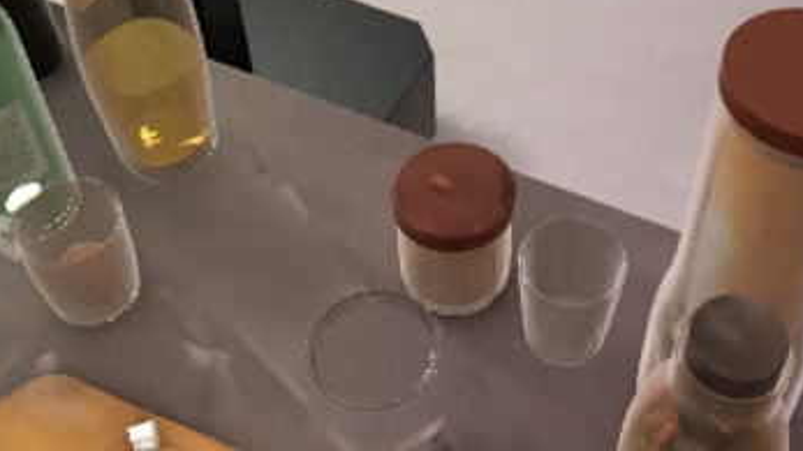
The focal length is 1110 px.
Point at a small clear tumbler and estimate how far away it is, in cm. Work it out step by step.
Position in the image: (561, 327)
Edge pixels: (572, 217), (572, 365)
Size in pixels = 365 - 217 = 148 px
Physical size ≈ 11.0 cm
Depth = focal length · physical size / size in pixels = 1110 · 11.0 / 148 = 82.5 cm
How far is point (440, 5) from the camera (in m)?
2.387
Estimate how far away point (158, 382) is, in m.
0.799
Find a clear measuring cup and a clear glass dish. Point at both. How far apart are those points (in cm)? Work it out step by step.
Clear measuring cup: pixel (93, 209), depth ≈ 82.9 cm
Clear glass dish: pixel (378, 327), depth ≈ 83.5 cm
Difference across the image ≈ 22.9 cm
Depth difference = 83.5 - 82.9 = 0.6 cm
Straight-line distance = √(difference across the image² + depth difference²) = √(22.9² + 0.6²) = 22.9 cm
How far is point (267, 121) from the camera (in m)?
0.975
